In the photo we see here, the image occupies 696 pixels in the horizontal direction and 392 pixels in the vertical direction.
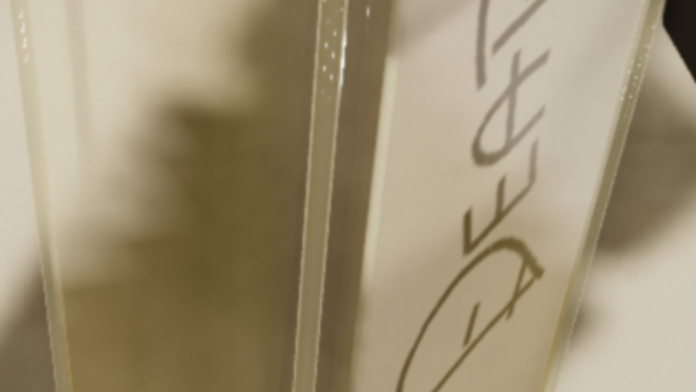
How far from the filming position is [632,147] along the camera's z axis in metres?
0.15

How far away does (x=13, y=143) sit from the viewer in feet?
0.48

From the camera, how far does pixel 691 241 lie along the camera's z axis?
0.511 feet

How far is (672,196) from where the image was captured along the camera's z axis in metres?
0.15

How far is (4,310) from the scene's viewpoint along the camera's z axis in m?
0.17

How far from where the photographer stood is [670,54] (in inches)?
5.41

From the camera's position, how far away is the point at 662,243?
0.512 feet
